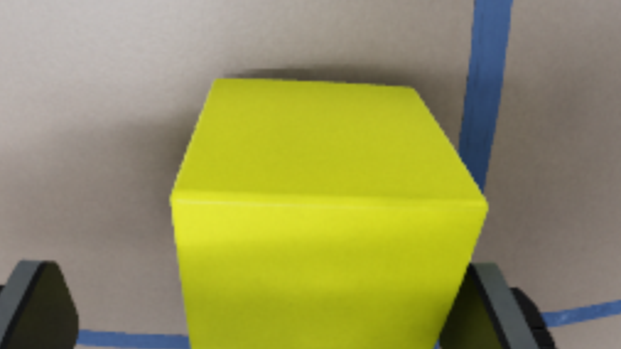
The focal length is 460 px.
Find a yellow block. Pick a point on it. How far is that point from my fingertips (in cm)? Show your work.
Where the fingertips would meet: at (256, 288), depth ≈ 9.0 cm
Yellow block: at (359, 188), depth ≈ 6.9 cm
Ahead = object depth - fingertip depth = 6.9 - 9.0 = -2.1 cm
Right of the fingertips ≈ 1.6 cm
Down from the fingertips ≈ -2.0 cm
Distance = sqrt(ahead^2 + right^2 + down^2) = sqrt((-2.1)^2 + 1.6^2 + (-2.0)^2) = 3.3 cm
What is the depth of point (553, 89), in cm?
10.6
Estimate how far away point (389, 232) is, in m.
0.07
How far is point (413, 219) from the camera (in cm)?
6.7
